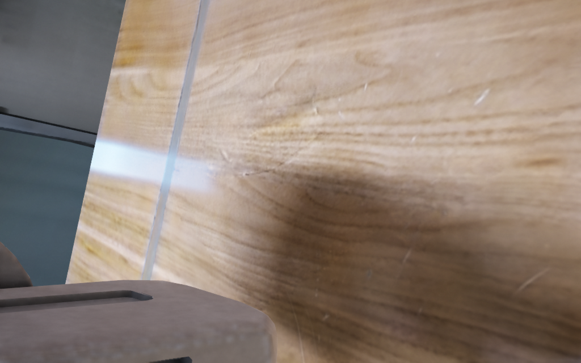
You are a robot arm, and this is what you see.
greater camera distance (the point at (3,249), the point at (42,91)) ... The point at (42,91).
the point at (80,274) z-depth ... 70.7 centimetres.
range to the point at (547,219) ... 25.7 centimetres.
